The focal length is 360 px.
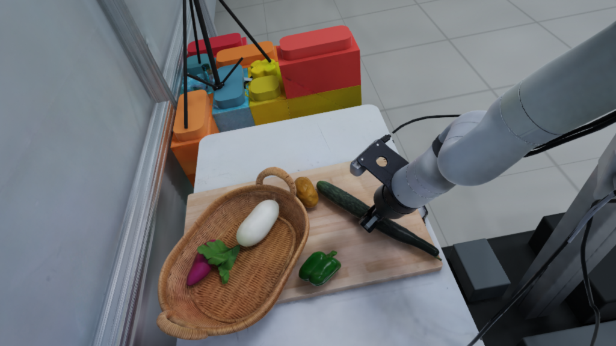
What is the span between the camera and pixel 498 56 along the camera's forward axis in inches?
87.12

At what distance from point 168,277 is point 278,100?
86.9cm

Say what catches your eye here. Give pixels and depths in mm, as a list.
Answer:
- white radish (225,259): 803 mm
- green bell pepper (321,267): 723 mm
- purple vegetable (200,262): 790 mm
- red block (330,68): 1366 mm
- green cucumber (420,243): 757 mm
- light stand (199,12): 1288 mm

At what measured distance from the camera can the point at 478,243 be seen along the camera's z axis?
1150mm

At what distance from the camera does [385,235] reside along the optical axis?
0.818 meters

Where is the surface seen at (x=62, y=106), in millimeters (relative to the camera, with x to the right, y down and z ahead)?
(-609, -165, 892)

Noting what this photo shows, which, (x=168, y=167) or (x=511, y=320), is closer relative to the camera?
(x=511, y=320)

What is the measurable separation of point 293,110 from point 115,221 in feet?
2.563

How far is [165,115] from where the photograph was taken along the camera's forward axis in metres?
1.405

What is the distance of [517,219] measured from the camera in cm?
144.4

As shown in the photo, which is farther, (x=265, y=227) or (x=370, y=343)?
(x=265, y=227)

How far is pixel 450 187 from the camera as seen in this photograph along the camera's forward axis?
0.536 m

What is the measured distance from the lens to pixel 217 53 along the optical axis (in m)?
1.698

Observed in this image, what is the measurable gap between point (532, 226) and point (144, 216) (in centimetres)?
141.6

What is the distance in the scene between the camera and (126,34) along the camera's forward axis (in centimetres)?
125.1

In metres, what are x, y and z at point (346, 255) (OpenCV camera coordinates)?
(0.086, 0.183, 0.796)

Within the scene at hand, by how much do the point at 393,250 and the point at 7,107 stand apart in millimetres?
850

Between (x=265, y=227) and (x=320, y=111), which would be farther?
(x=320, y=111)
